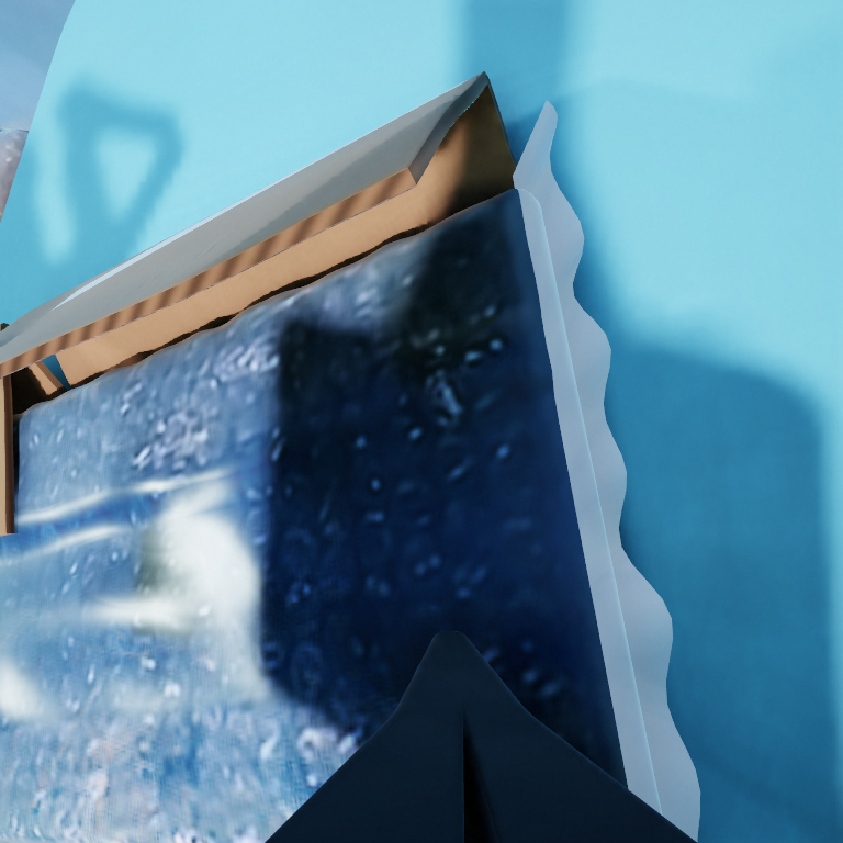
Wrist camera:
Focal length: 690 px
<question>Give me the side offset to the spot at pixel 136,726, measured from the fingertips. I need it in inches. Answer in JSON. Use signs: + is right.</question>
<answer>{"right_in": -3}</answer>
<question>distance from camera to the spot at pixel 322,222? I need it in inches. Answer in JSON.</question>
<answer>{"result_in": 4}</answer>
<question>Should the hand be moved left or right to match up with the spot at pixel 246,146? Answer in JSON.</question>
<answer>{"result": "left"}</answer>
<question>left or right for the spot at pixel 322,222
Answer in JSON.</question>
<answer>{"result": "left"}</answer>
